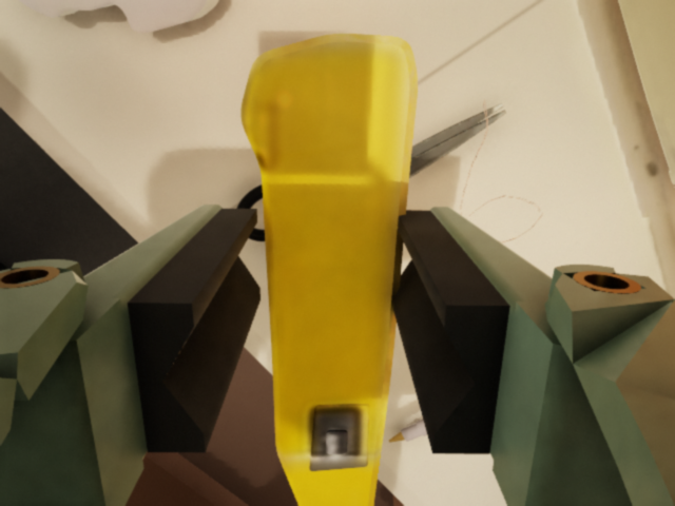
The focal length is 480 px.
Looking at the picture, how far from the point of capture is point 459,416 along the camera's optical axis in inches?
2.39

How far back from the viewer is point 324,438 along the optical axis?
11.4 cm

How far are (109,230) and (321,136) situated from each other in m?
0.603

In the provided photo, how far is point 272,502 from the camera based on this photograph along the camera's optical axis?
60.33 inches

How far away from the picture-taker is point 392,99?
9.1 centimetres

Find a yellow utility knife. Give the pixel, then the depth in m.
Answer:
[300, 105], 0.091 m

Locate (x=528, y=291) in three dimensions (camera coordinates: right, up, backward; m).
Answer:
(0.023, -0.005, -0.058)

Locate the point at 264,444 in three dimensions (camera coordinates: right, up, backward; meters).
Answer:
(-0.213, -0.556, -1.390)

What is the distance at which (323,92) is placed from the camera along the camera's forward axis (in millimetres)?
90

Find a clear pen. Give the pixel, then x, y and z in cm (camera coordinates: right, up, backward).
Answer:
[421,429], at (4.4, -9.3, -25.2)

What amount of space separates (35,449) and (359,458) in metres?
0.083

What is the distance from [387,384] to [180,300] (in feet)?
0.220

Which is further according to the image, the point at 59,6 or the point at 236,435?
the point at 236,435

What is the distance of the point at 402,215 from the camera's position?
0.321 feet

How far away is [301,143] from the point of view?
93 millimetres

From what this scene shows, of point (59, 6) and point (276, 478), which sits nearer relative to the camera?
point (59, 6)

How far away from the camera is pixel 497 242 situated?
0.077 m

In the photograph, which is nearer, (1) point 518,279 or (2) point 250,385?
(1) point 518,279

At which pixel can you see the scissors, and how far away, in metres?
(444, 147), 0.177 metres
